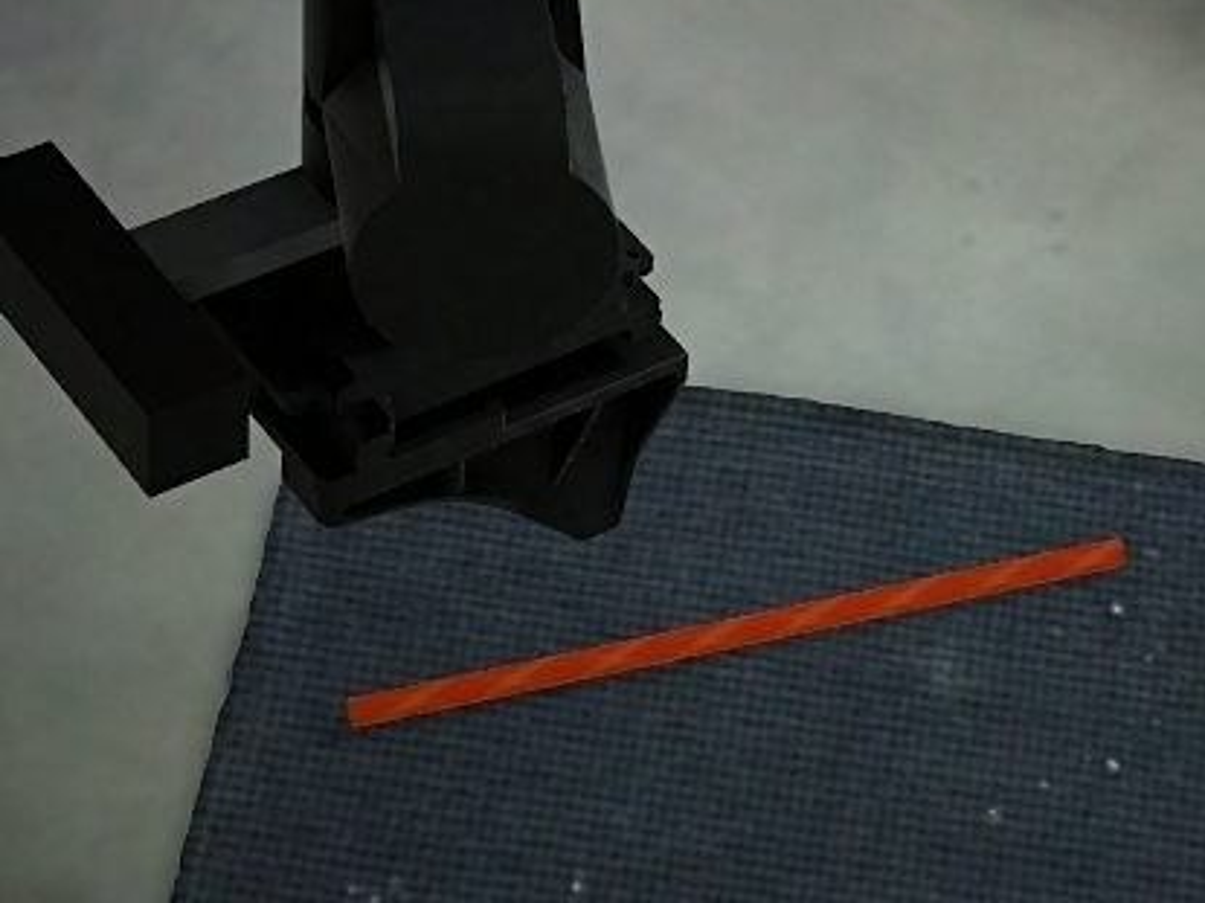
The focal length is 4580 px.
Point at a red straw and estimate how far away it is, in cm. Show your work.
Location: (721, 631)
Edge pixels: (348, 713), (1123, 551)
Size in pixels = √((1123 − 348)² + (713 − 551)²) = 792 px
Physical size ≈ 22.5 cm
Depth = focal length × physical size / size in pixels = 4580 × 22.5 / 792 = 130.1 cm
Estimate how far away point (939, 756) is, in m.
1.270
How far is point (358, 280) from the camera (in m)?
0.951
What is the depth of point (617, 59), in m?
1.412
